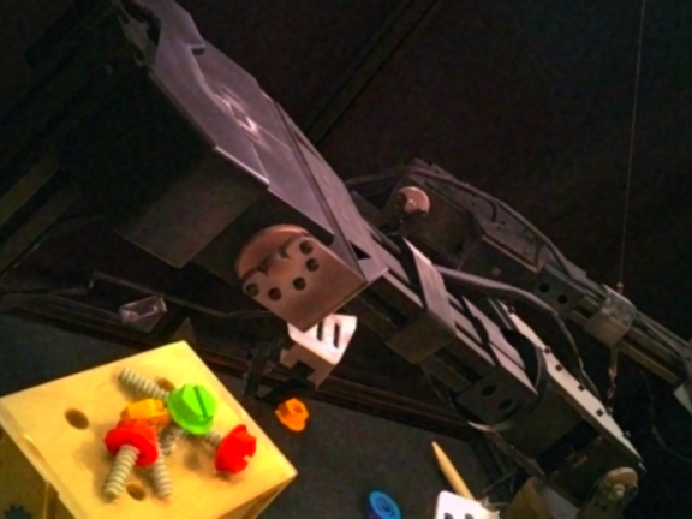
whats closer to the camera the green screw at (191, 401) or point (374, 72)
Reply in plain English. Closer: the green screw at (191, 401)
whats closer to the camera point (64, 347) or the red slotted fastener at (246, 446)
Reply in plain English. Closer: the red slotted fastener at (246, 446)
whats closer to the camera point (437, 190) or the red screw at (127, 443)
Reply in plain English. Closer: the red screw at (127, 443)
